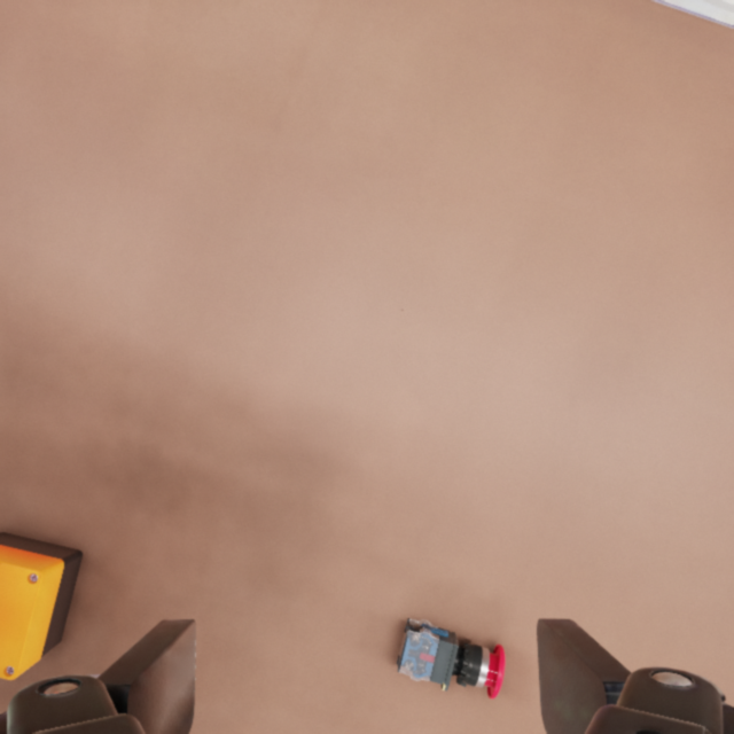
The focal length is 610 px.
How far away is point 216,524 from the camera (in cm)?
50.0

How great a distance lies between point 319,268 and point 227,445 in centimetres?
16.5

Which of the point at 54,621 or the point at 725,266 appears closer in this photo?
the point at 54,621

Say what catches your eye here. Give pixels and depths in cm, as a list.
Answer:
- red button (435, 662): 46.3 cm

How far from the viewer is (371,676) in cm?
49.2

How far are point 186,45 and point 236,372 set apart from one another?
0.284 m

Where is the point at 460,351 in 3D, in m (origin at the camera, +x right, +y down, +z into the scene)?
(0.078, -0.013, 0.508)

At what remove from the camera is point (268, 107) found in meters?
0.521

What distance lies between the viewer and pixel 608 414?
1.655 feet

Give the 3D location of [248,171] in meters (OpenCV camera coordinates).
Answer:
(-0.100, -0.165, 0.517)

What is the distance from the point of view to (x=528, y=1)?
0.526 metres

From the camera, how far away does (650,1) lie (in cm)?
52.6

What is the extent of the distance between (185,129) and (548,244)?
32.3 centimetres

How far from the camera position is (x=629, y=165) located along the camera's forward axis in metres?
0.517

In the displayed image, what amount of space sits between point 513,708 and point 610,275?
361 millimetres

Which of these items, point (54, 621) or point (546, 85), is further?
point (546, 85)

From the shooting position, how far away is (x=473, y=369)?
1.663 feet
